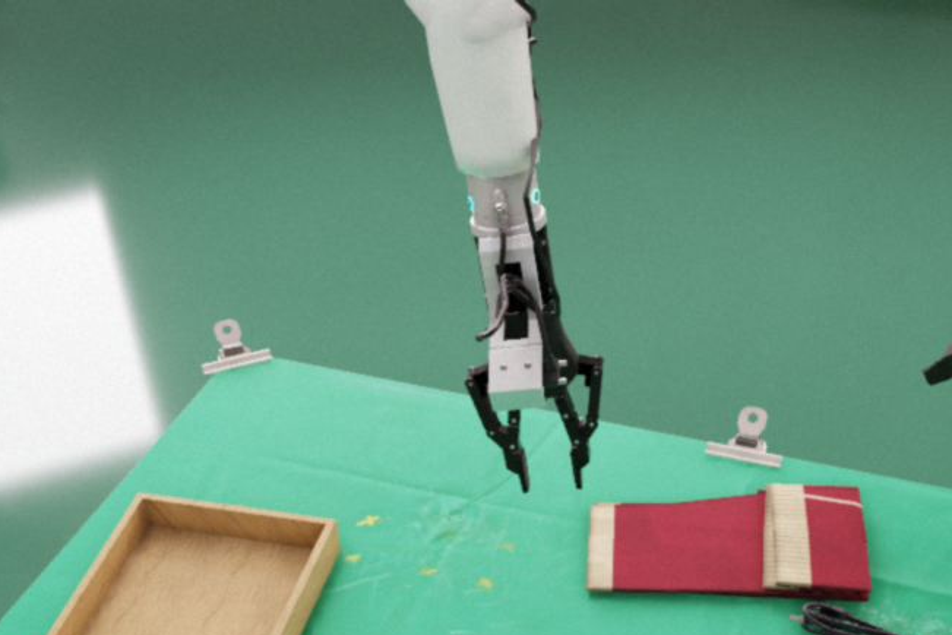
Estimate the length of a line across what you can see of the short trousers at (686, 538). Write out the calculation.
True span: about 25.8 cm
Edge pixels: (589, 535), (866, 544)
Span in pixels = sqrt((866 - 589)^2 + (544 - 535)^2) = 277 px
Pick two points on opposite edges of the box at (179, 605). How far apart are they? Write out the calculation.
True span: about 21.1 cm
Edge pixels: (76, 588), (303, 627)
Span in pixels = sqrt((303 - 76)^2 + (627 - 588)^2) = 230 px
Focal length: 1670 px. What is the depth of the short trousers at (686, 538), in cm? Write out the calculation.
Depth = focal length * true span / span in pixels = 1670 * 25.8 / 277 = 155.5 cm
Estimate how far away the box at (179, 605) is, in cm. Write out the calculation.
Depth = focal length * true span / span in pixels = 1670 * 21.1 / 230 = 153.2 cm
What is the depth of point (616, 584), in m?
1.534
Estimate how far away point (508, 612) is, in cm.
152.4
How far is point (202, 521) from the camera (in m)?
1.612
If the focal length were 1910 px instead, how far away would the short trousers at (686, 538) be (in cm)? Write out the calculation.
Depth = focal length * true span / span in pixels = 1910 * 25.8 / 277 = 177.9 cm
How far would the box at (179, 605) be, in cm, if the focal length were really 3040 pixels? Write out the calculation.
Depth = focal length * true span / span in pixels = 3040 * 21.1 / 230 = 278.9 cm
